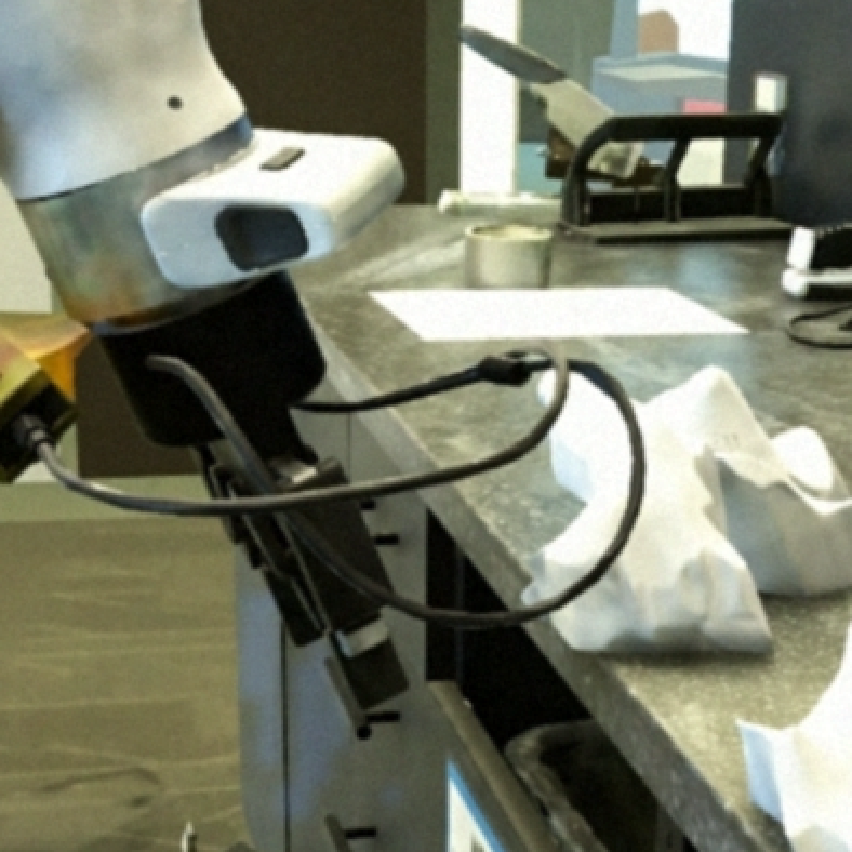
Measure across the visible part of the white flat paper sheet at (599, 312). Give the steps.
Actual size: about 27.9 cm
Opposite edges: (398, 315), (709, 311)
Apparent size = sqrt((709 - 398)^2 + (315 - 311)^2) = 311 px
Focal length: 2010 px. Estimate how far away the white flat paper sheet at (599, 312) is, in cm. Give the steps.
Distance from the camera = focal length * actual size / apparent size = 2010 * 27.9 / 311 = 180.3 cm
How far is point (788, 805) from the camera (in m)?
0.728
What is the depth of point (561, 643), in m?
1.011
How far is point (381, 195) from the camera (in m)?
0.708
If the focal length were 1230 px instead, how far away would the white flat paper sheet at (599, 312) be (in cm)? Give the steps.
Distance from the camera = focal length * actual size / apparent size = 1230 * 27.9 / 311 = 110.3 cm
